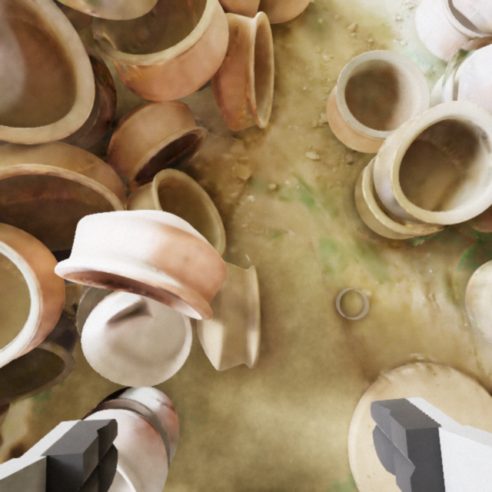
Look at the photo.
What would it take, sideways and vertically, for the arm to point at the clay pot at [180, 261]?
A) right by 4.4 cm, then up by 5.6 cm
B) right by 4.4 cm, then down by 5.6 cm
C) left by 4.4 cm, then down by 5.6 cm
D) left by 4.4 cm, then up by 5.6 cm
D)
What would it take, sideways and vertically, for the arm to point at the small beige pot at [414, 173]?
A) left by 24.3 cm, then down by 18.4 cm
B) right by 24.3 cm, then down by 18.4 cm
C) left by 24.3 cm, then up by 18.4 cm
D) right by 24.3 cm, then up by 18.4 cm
D)
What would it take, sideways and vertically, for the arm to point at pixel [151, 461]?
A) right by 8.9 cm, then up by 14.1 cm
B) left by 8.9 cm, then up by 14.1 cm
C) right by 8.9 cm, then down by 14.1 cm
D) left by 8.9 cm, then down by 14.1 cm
D)
